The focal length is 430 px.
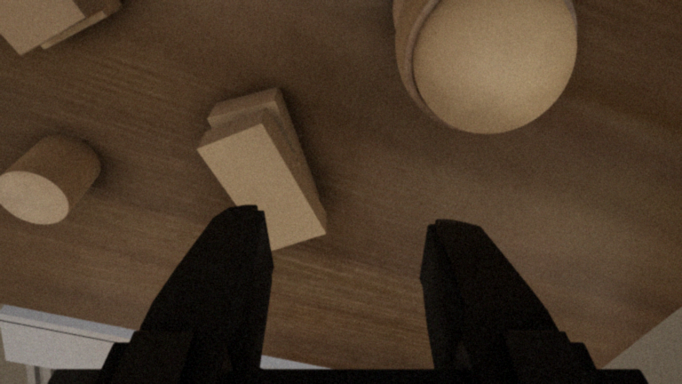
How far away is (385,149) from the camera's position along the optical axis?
0.660ft

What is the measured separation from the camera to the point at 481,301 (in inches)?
3.04

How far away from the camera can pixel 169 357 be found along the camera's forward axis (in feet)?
0.21

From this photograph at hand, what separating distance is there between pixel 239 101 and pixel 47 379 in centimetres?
35.4

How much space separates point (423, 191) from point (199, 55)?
0.12 meters

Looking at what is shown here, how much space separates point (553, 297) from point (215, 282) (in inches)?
9.72

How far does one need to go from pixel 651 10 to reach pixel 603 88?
3.3 cm

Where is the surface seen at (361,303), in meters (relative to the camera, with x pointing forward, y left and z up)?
(0.267, -0.013, -0.070)

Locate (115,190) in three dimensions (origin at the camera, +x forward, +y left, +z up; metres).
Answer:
(0.214, 0.113, 0.001)

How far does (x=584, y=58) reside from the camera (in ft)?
0.58

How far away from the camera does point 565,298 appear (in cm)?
26.6

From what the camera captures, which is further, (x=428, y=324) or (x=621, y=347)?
(x=621, y=347)

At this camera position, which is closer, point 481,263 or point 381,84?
point 481,263

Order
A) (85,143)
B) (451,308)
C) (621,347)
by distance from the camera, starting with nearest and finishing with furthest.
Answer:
(451,308), (85,143), (621,347)

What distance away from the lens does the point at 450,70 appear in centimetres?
10.4

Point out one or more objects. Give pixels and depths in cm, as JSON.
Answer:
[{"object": "light wooden cylinder", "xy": [55, 173], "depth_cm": 17.6}, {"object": "wooden block", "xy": [232, 147], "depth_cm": 16.6}]

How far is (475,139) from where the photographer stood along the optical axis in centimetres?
19.8

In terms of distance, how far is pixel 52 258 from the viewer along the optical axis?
0.793ft
